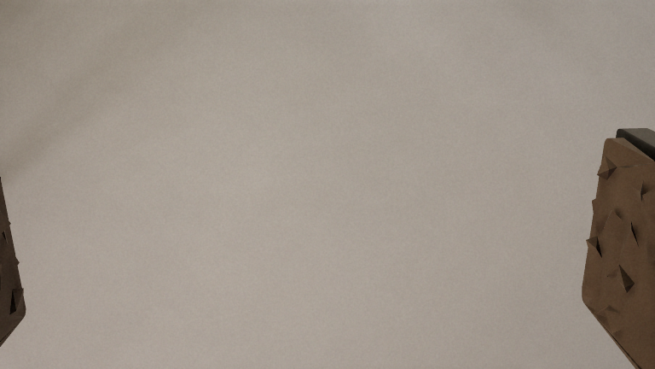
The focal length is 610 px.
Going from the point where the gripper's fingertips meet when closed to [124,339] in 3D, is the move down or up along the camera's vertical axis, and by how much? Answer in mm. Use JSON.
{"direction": "down", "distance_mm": 223}

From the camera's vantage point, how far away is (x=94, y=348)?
883mm

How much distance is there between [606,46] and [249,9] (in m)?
0.706

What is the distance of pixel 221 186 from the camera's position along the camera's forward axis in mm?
917

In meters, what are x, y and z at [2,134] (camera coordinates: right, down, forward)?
(-0.425, -0.065, 0.792)

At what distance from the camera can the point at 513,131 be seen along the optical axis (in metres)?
1.111

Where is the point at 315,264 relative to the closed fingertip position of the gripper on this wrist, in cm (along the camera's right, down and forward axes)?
(-1.6, 12.5, 91.6)

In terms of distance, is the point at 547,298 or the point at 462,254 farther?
the point at 547,298

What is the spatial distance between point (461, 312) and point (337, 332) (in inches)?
9.99

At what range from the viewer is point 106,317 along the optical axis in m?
0.882

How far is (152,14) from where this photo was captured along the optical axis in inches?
33.04

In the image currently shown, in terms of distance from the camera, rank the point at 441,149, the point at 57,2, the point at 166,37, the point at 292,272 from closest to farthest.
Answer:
the point at 57,2, the point at 166,37, the point at 292,272, the point at 441,149

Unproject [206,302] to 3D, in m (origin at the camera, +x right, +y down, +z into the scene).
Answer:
(-0.187, 0.183, 0.938)

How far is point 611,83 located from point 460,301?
0.519 m

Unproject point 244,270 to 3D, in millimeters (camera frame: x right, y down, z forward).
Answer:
(-131, 135, 953)

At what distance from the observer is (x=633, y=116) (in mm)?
1219

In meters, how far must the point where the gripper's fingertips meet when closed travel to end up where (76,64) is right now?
0.819

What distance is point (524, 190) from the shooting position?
45.01 inches

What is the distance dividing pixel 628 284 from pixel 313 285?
94.5cm

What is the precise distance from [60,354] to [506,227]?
0.786 m

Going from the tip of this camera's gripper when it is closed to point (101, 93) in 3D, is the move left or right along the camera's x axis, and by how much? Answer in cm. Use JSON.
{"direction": "left", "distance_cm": 30.6}

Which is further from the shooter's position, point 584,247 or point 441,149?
point 584,247

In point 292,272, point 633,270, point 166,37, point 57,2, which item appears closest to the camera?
point 633,270

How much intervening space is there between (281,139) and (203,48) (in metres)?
0.180

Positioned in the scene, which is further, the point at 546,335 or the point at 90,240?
the point at 546,335

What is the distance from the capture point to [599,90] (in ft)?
3.851

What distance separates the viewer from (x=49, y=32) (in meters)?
0.794
